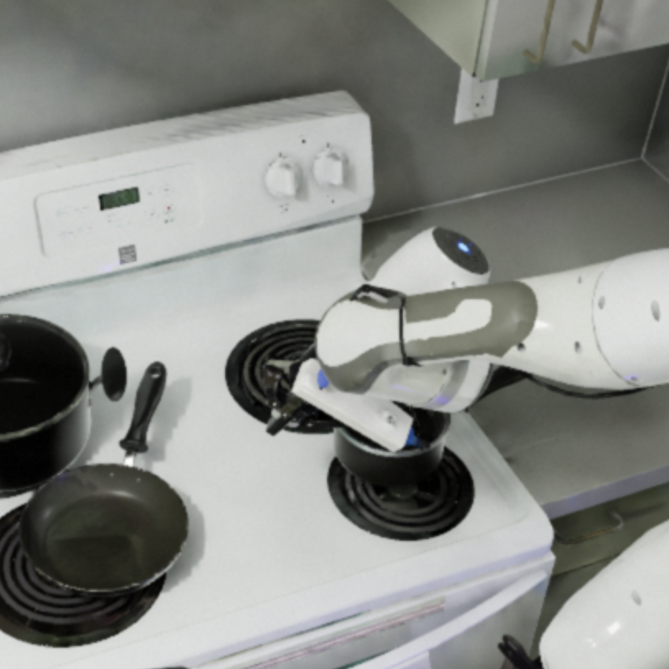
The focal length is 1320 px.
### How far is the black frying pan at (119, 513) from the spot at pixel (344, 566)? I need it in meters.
0.29 m

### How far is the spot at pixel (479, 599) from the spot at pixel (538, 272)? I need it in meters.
0.61 m

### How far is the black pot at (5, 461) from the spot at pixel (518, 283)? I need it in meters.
0.73 m

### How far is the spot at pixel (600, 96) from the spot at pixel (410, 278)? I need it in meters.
0.99 m

